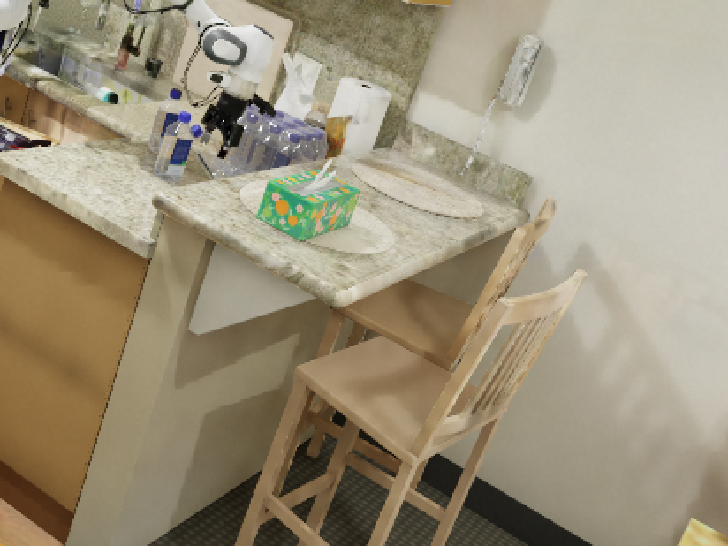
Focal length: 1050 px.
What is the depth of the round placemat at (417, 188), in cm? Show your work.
Real size ≈ 39.6 cm
Edges: (351, 164), (483, 213)
Apparent size = √((483 - 351)² + (213 - 164)²) = 141 px
Distance from the camera = focal length · real size / apparent size = 1050 · 39.6 / 141 = 294.9 cm
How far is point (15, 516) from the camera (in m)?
2.63
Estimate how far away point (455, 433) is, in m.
2.35
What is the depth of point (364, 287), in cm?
217.2
